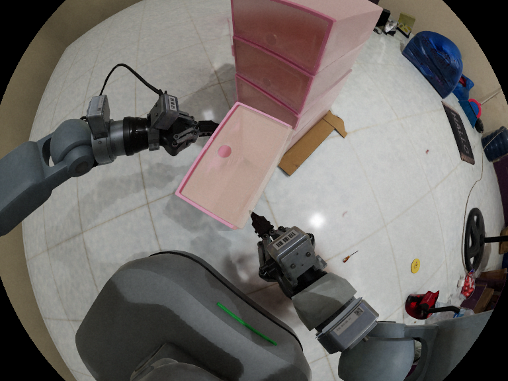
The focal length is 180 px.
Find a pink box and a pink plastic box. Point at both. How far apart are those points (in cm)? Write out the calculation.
Pink box: at (260, 65), depth ≈ 33.3 cm
Pink plastic box: at (260, 140), depth ≈ 30.2 cm
Gap across the image ≈ 18.3 cm
Depth gap = 33.3 - 30.2 = 3.1 cm
Distance = √(gap across the image² + depth gap²) = √(18.3² + 3.1²) = 18.6 cm
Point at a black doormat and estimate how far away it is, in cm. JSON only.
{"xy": [452, 122], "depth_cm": 71.9}
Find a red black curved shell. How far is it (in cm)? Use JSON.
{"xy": [418, 306], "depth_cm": 42.4}
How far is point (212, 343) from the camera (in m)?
0.250
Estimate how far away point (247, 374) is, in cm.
23.1
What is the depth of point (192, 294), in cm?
29.2
